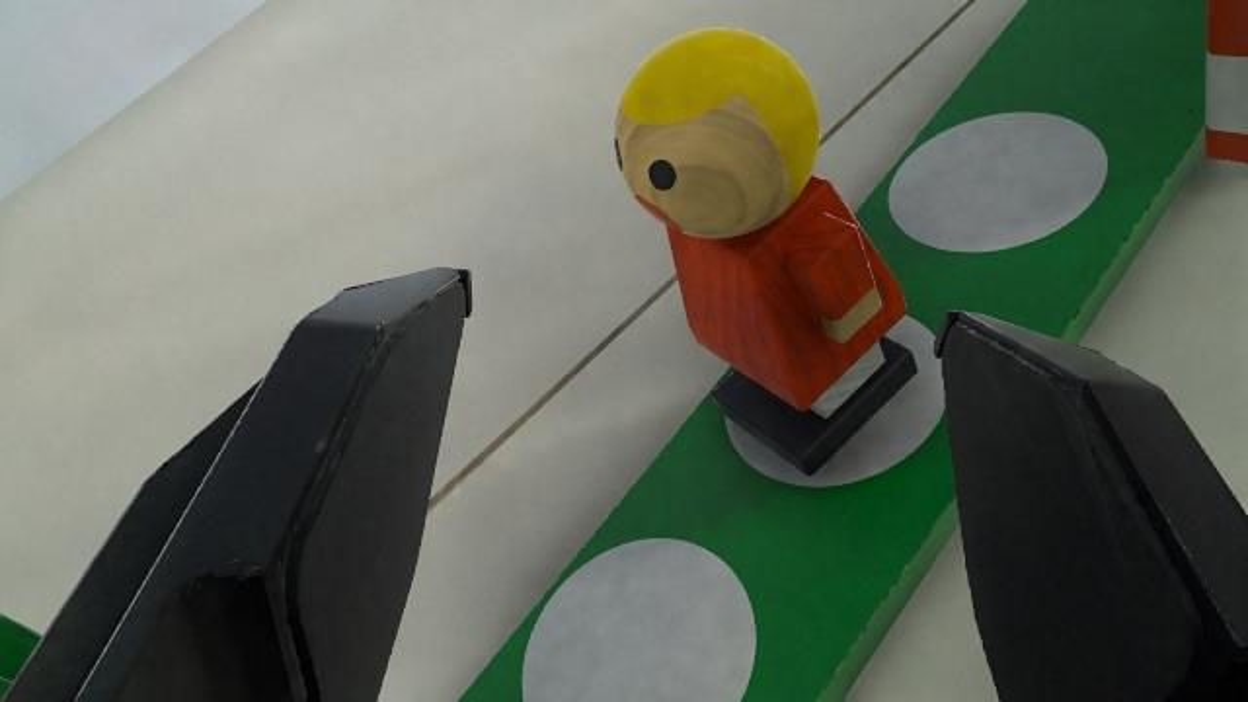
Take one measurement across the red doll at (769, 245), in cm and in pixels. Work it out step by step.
True size ≈ 3.3 cm
Endpoints: (678, 282), (852, 212)
Apparent size = √((852 − 678)² + (282 − 212)²) = 188 px
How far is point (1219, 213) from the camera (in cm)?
18.1
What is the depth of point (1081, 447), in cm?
7.2
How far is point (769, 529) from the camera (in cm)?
16.7
